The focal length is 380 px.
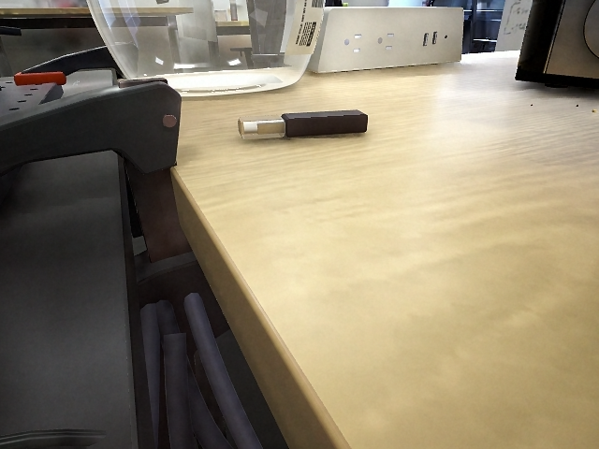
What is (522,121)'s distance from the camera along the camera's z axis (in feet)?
0.684

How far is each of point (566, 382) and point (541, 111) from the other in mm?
215

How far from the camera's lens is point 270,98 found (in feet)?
0.877

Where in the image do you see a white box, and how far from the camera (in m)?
[419, 26], 0.390 m

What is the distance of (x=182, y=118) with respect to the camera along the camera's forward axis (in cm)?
21.9

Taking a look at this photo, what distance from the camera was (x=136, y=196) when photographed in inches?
5.87

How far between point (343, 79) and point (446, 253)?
0.283 m

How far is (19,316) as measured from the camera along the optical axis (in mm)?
90

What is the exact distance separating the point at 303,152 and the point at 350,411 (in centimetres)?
12.3

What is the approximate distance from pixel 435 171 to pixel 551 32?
0.698 feet

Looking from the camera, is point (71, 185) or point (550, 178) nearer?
point (550, 178)

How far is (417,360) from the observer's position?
0.217 feet

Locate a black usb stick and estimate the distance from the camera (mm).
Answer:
[343, 122], 182 mm

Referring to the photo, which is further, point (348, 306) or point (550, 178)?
point (550, 178)

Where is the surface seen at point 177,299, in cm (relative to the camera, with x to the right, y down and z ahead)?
(-5.4, 3.4, 17.0)

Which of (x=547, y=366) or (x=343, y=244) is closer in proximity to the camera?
(x=547, y=366)

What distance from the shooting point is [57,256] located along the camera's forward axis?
0.368 ft

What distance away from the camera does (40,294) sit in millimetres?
97

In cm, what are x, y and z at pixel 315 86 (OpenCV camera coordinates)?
(1.3, -11.2, 30.9)
